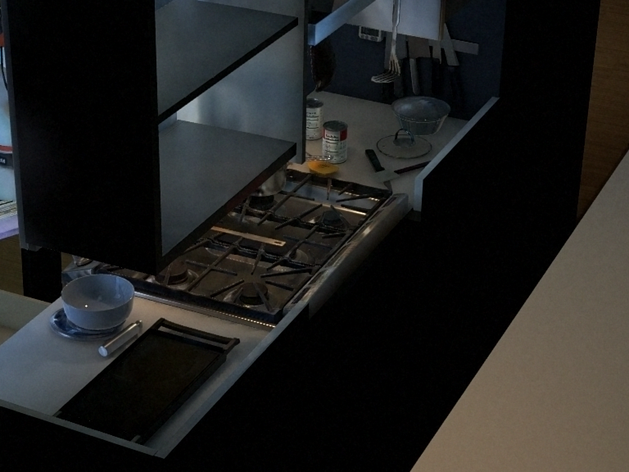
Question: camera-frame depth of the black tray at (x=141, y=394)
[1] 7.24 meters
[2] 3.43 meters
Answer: 2

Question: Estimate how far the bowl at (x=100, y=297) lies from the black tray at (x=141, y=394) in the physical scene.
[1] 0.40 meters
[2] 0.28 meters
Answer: 1

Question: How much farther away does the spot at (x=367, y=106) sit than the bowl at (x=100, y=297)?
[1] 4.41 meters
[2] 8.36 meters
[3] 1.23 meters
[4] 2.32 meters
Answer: 3

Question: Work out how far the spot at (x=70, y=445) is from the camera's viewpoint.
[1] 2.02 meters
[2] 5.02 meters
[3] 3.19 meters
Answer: 3

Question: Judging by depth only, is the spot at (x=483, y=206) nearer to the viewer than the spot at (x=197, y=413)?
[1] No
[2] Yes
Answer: 1

